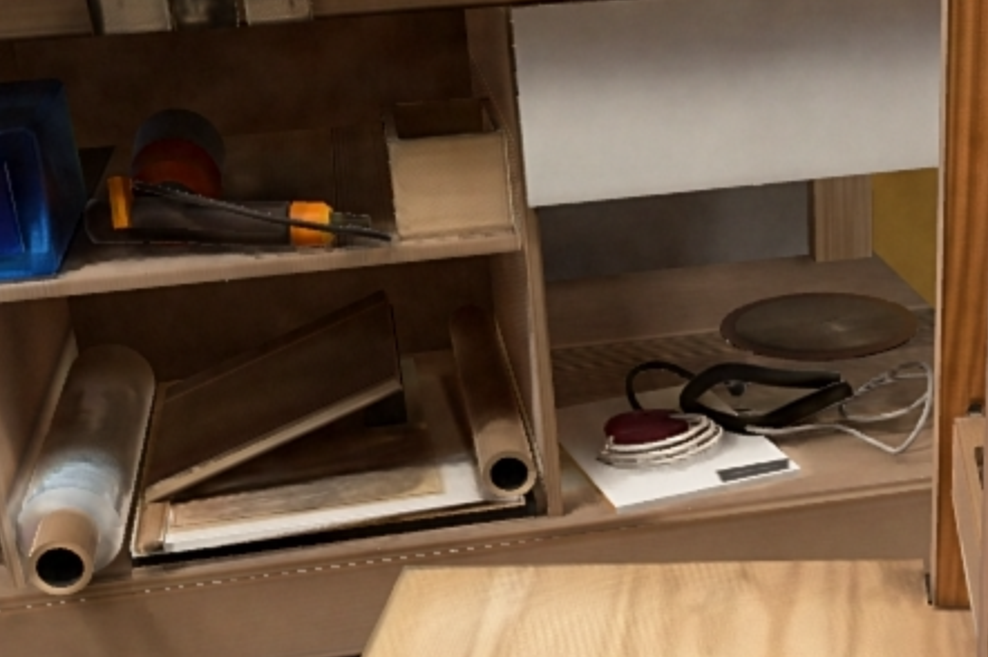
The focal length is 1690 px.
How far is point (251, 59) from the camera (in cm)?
190.2
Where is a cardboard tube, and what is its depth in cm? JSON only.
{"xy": [486, 378], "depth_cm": 179.5}
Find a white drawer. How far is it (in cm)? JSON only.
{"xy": [656, 92], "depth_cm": 149.0}
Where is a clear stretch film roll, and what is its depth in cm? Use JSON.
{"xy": [110, 436], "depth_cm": 167.5}
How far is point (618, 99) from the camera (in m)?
1.485
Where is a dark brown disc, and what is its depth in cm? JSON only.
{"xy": [758, 331], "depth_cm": 211.2}
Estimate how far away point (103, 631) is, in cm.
158.9
